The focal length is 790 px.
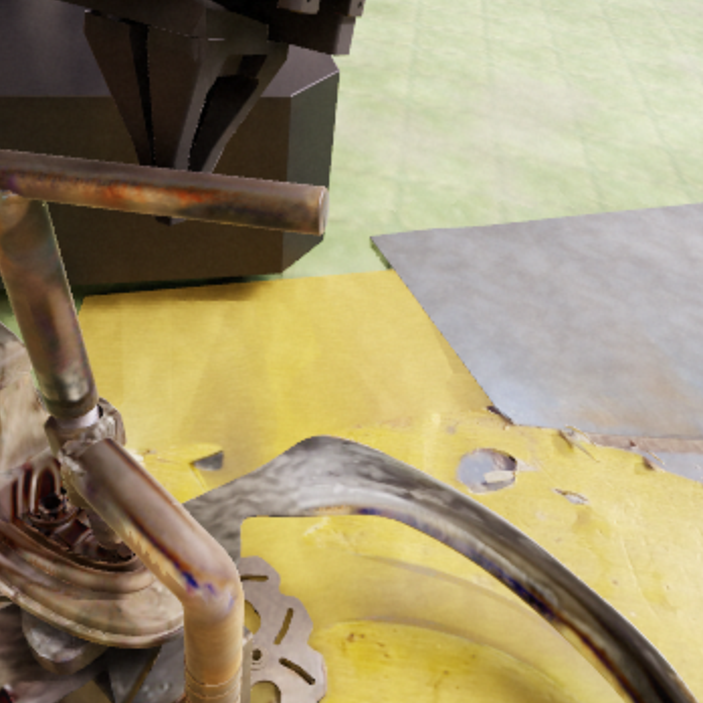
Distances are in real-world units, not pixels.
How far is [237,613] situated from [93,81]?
54.1 cm

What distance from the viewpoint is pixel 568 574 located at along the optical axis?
0.565 metres

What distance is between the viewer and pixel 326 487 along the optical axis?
0.538m

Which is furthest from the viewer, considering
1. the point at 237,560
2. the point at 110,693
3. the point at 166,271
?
the point at 166,271

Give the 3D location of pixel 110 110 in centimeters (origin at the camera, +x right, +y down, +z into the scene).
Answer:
(-21.8, -21.8, 70.3)

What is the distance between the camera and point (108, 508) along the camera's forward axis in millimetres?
344

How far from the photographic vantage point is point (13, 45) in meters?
0.753

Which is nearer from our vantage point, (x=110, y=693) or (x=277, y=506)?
(x=110, y=693)

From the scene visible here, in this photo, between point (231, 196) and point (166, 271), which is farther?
point (166, 271)

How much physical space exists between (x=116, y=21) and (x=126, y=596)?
0.997ft

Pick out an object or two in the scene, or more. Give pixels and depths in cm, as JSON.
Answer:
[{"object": "large curved dark tube", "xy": [297, 491], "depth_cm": 53.2}]

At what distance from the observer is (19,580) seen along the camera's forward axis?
1.421 ft

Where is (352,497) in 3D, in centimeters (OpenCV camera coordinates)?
(0.1, 9.9, 53.8)

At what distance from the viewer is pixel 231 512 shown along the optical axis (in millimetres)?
513

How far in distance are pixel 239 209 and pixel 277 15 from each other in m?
0.074

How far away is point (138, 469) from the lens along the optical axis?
0.354 meters

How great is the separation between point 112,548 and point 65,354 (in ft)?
0.463

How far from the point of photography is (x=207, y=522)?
50.8cm
